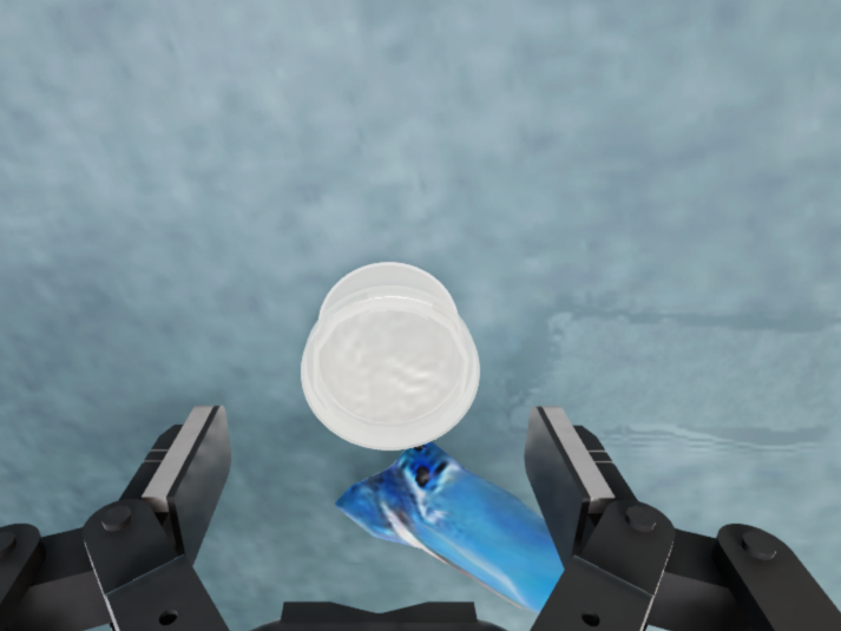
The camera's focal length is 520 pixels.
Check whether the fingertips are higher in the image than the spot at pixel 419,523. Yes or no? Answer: yes
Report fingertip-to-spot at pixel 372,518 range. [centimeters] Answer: 10
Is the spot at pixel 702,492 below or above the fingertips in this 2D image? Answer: below
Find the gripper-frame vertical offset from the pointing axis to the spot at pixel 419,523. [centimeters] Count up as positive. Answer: -8
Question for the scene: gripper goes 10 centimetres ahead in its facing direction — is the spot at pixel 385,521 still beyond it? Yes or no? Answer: no
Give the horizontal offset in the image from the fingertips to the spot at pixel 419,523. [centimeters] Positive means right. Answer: 2
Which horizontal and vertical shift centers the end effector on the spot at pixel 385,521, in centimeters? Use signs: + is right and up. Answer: [0, -9]
